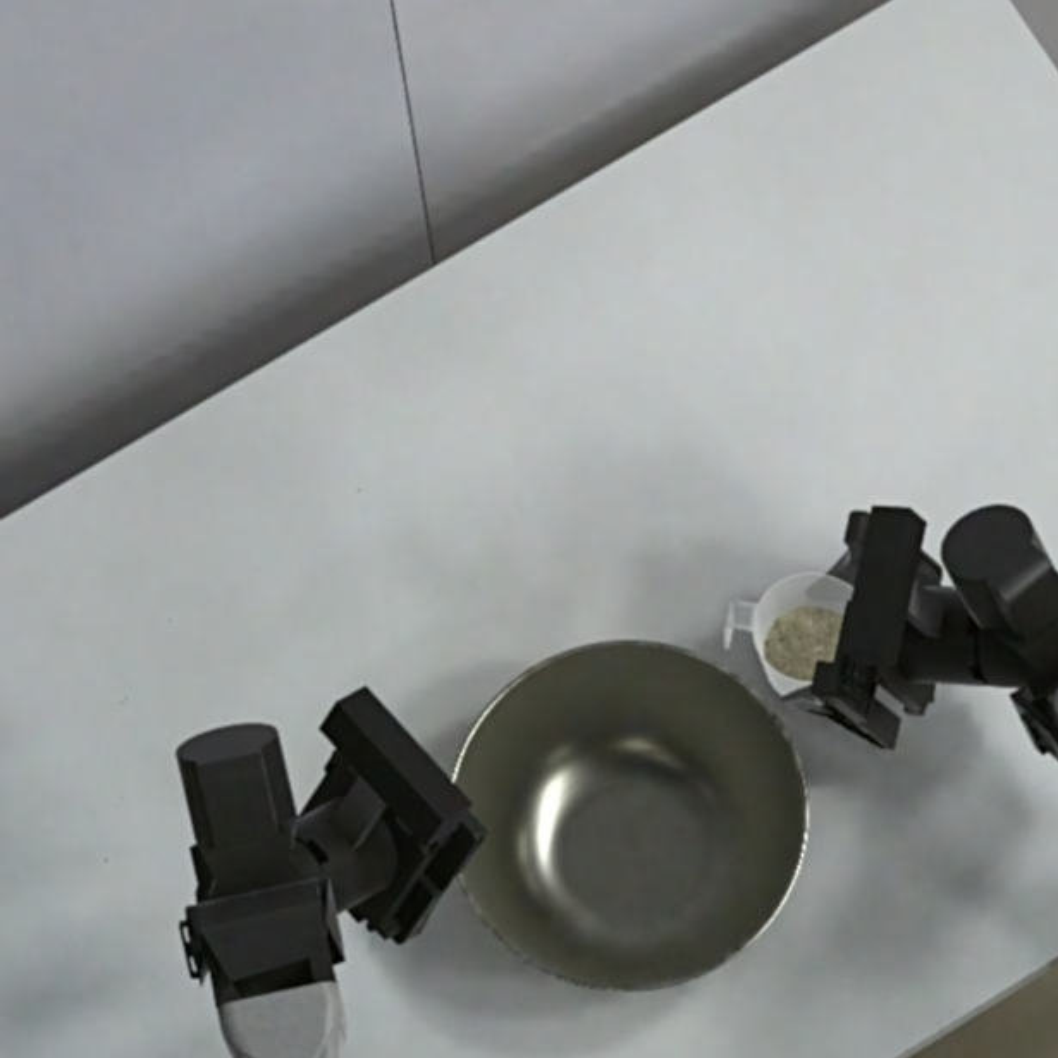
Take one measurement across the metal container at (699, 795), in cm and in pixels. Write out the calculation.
True size ~ 21.0 cm
Opposite edges: (621, 640), (640, 990)
Size in pixels = sqrt((640 - 621)**2 + (990 - 640)**2) = 351 px
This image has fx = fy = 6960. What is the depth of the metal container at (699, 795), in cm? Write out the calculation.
Depth = focal length * true size / size in pixels = 6960 * 21.0 / 351 = 416.4 cm
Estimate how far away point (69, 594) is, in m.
4.254
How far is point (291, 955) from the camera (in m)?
3.715
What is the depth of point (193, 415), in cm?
428.7
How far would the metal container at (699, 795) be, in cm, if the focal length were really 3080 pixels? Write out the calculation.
Depth = focal length * true size / size in pixels = 3080 * 21.0 / 351 = 184.3 cm
